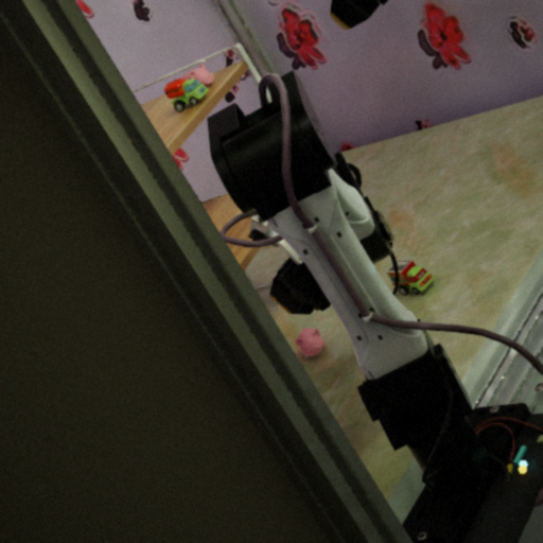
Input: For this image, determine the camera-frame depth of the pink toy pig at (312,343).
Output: about 157.6cm
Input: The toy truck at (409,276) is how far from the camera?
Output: about 157.5cm
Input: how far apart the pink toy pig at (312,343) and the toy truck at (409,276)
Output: about 15.1cm
